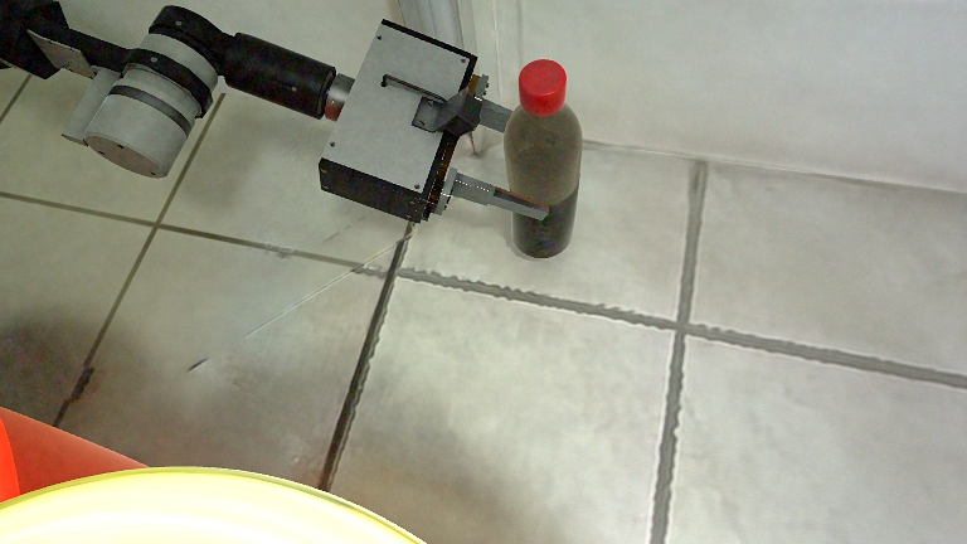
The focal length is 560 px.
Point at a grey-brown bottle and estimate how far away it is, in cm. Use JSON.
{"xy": [540, 154], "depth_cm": 39.9}
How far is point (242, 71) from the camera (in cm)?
42.1
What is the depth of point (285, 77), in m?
0.423
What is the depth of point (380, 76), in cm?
43.7
